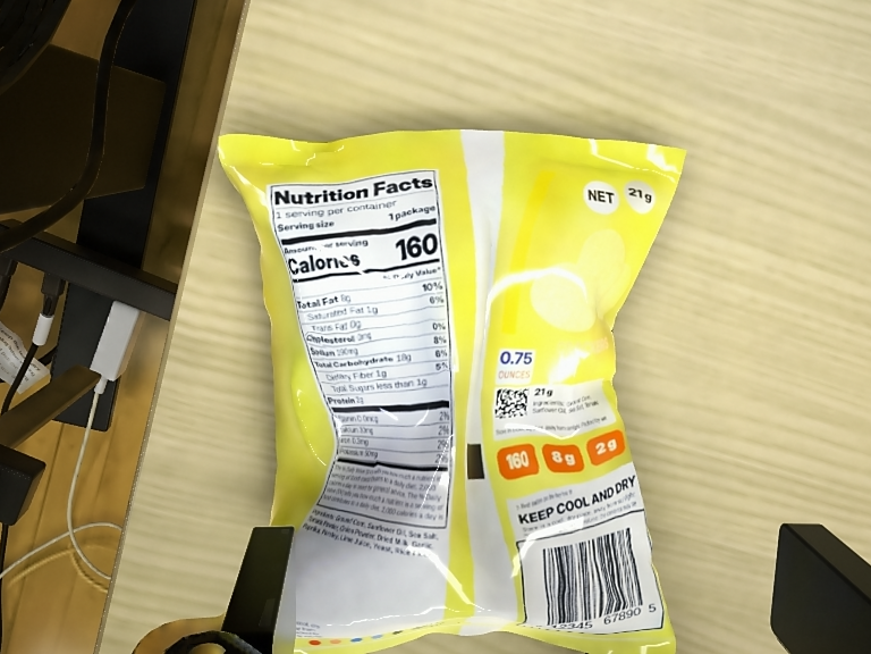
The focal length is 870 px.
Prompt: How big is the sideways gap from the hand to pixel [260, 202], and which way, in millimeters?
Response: left by 57 mm

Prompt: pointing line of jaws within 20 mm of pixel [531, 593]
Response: nope

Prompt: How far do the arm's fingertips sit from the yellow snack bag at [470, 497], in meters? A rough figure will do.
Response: about 0.06 m

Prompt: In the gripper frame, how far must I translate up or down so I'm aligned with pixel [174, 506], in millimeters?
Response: down by 38 mm

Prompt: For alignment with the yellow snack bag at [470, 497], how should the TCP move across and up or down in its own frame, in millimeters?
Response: left by 2 mm, down by 15 mm

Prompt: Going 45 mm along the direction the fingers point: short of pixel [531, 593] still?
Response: yep

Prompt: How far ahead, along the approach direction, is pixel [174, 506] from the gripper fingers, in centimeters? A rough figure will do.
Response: about 11 cm

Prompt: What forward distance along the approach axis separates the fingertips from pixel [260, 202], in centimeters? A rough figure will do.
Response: about 8 cm

